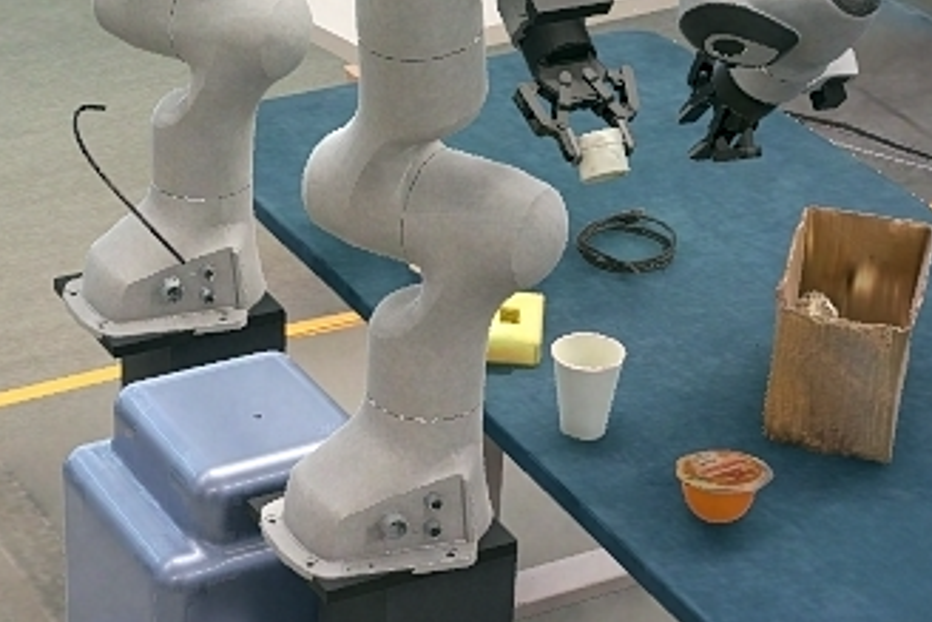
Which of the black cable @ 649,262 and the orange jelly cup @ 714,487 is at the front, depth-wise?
The orange jelly cup.
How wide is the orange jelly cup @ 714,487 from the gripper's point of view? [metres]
0.08 meters.
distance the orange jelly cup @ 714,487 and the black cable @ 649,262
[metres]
0.54 meters.
